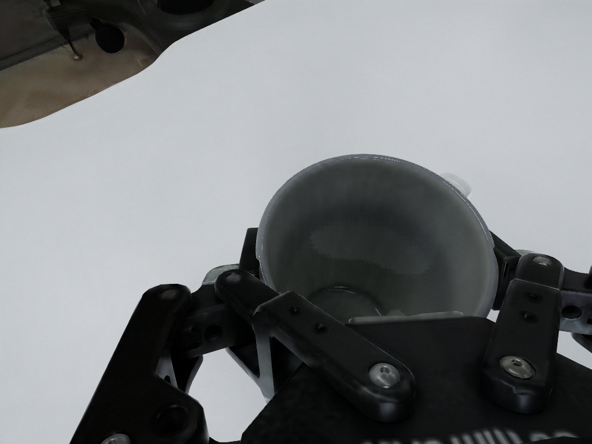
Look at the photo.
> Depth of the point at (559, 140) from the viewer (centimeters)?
35.9 centimeters
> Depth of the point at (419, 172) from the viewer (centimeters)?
14.9 centimeters
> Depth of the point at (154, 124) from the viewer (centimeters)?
38.3 centimeters
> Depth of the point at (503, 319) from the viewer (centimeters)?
8.4 centimeters
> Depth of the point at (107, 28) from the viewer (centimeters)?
160.9 centimeters
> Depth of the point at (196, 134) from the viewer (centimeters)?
37.4 centimeters
